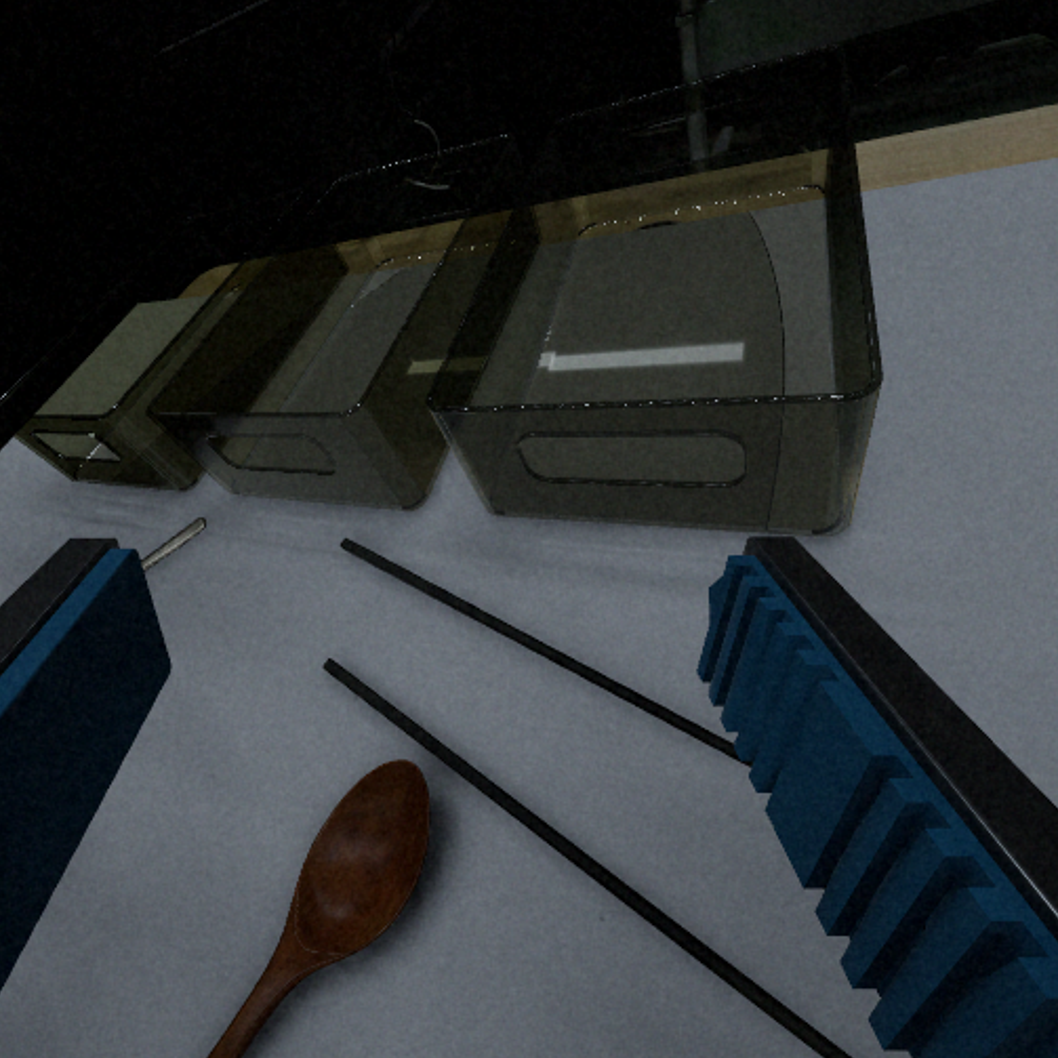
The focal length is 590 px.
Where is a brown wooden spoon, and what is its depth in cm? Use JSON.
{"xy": [394, 836], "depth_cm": 21.2}
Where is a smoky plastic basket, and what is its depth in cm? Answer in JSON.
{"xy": [341, 293], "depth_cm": 47.3}
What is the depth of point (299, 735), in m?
0.26
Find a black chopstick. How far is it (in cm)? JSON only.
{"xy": [501, 796], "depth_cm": 20.7}
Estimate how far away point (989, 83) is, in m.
1.32
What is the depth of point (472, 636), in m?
0.26
